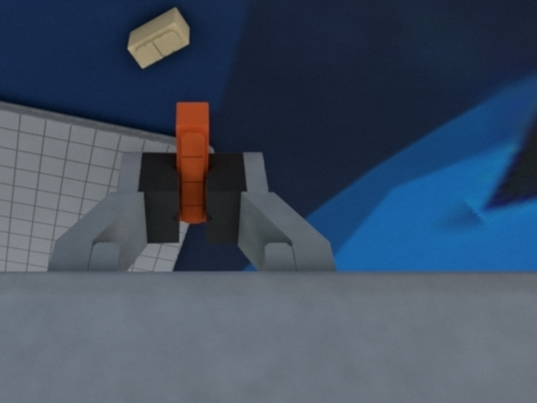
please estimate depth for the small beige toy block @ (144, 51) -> 16.2 centimeters
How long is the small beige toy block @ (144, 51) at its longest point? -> 1.8 centimeters
